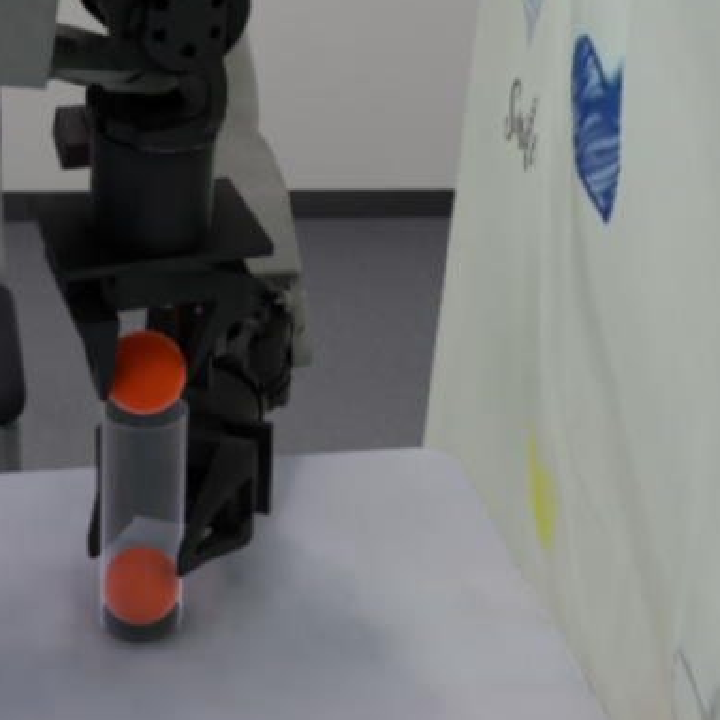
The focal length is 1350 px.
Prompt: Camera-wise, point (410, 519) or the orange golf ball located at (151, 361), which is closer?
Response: The orange golf ball located at (151, 361).

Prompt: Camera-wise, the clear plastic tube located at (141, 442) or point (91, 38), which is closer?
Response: Point (91, 38).

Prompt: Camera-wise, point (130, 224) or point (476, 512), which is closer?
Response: Point (130, 224).

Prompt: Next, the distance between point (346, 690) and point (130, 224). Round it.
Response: 28 cm.

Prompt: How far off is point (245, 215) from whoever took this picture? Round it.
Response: 66 cm.

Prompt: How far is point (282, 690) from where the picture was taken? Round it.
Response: 72 cm.

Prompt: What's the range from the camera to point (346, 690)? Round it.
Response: 72 cm.

